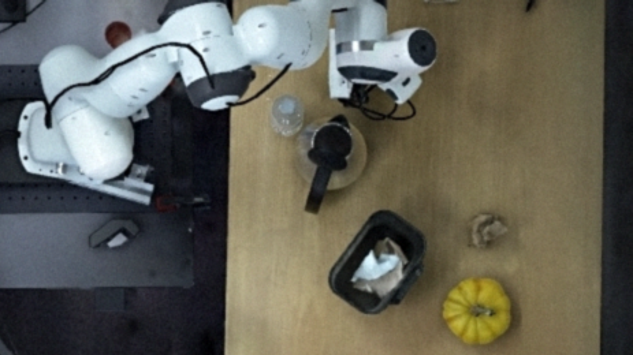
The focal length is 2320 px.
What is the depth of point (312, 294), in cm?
454.5
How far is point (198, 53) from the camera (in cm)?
389.7
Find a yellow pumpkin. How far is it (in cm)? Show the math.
Pixel: (477, 316)
Edges: (443, 311), (509, 311)
Apparent size = 509 − 443 = 66 px
True size ≈ 12.8 cm
Depth = focal length × true size / apparent size = 2320 × 12.8 / 66 = 449.9 cm
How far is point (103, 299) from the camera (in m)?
5.208
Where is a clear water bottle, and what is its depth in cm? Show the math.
Pixel: (283, 126)
Edges: (271, 115), (303, 115)
Apparent size = 303 − 271 = 32 px
True size ≈ 6.2 cm
Depth = focal length × true size / apparent size = 2320 × 6.2 / 32 = 449.5 cm
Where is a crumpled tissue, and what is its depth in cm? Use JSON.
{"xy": [378, 268], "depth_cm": 442.3}
